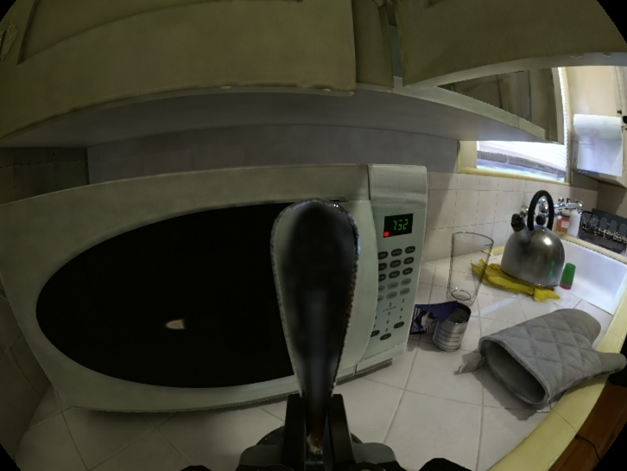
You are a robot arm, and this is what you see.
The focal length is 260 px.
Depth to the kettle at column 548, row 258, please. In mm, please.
422 mm

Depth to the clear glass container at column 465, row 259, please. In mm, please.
413 mm

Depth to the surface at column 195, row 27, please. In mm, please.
145 mm

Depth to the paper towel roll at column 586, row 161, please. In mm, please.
744 mm

